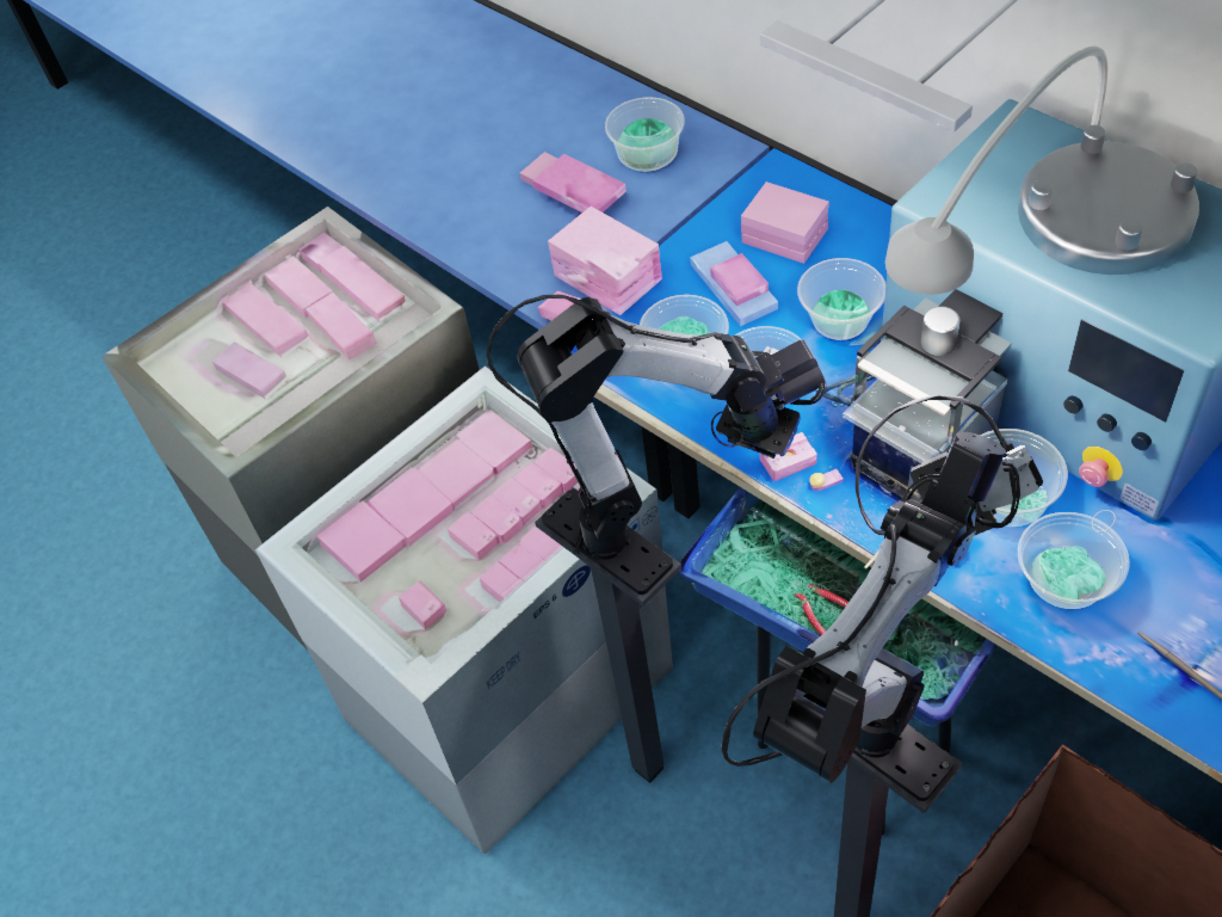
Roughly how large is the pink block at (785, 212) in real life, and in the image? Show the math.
True size ≈ 12.0 cm
Endpoints: (750, 201), (819, 224)
Apparent size = sqrt((819 - 750)^2 + (224 - 201)^2) = 73 px
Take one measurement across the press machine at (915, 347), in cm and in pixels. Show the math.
True size ≈ 17.2 cm
Endpoints: (867, 340), (1001, 360)
Apparent size = sqrt((1001 - 867)^2 + (360 - 340)^2) = 135 px
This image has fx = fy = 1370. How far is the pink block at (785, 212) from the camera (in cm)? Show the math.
Distance from the camera = focal length * true size / apparent size = 1370 * 12.0 / 73 = 225.2 cm
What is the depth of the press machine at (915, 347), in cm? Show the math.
Distance from the camera = focal length * true size / apparent size = 1370 * 17.2 / 135 = 174.5 cm
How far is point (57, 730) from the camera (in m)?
2.712
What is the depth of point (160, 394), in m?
2.334
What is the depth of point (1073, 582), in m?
1.808
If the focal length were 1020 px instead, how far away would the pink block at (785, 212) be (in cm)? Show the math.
Distance from the camera = focal length * true size / apparent size = 1020 * 12.0 / 73 = 167.7 cm
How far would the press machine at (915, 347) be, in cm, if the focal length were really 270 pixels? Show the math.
Distance from the camera = focal length * true size / apparent size = 270 * 17.2 / 135 = 34.4 cm
